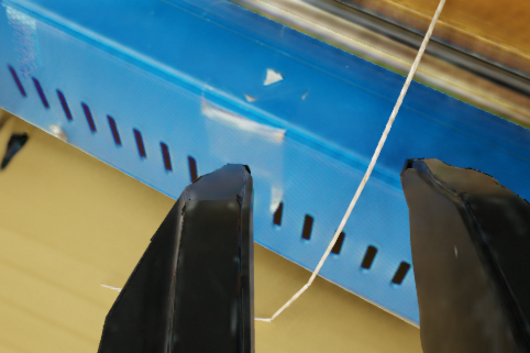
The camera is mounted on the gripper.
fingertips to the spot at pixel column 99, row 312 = 5.8in
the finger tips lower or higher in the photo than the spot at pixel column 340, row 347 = higher
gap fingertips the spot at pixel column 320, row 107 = 2.6in
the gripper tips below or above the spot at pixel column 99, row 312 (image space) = above
